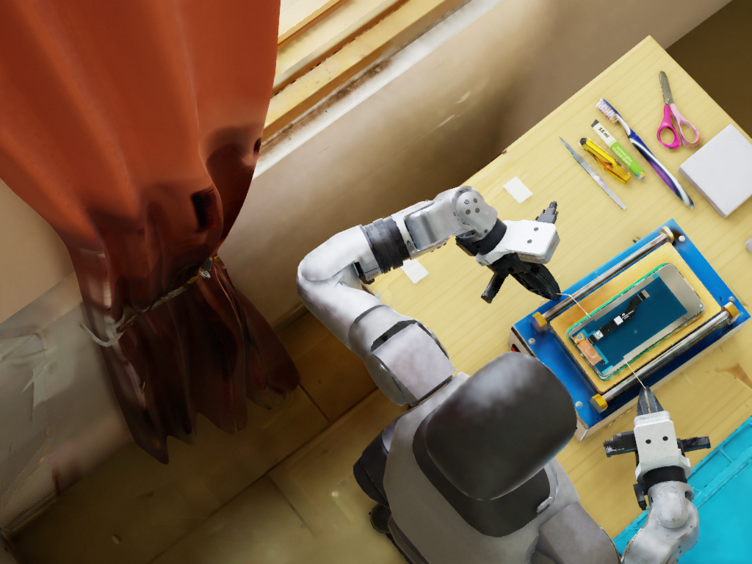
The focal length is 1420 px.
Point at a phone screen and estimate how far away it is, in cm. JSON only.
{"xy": [664, 291], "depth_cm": 177.7}
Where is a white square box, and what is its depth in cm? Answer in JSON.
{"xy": [726, 183], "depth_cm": 192.0}
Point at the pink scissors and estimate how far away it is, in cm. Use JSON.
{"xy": [667, 122], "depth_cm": 195.9}
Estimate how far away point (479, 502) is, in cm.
146.2
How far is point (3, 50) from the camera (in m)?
1.210
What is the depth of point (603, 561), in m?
1.478
